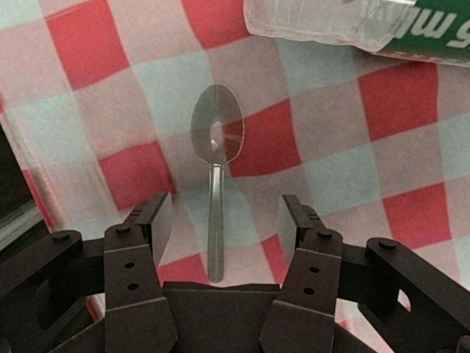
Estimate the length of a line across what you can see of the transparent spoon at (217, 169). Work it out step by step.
True size ≈ 12.5 cm
Opposite edges: (217, 83), (217, 282)
Size in the image = 282 - 83 = 199 px
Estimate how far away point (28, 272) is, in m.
0.086
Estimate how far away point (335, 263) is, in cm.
8.4
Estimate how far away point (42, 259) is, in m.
0.092
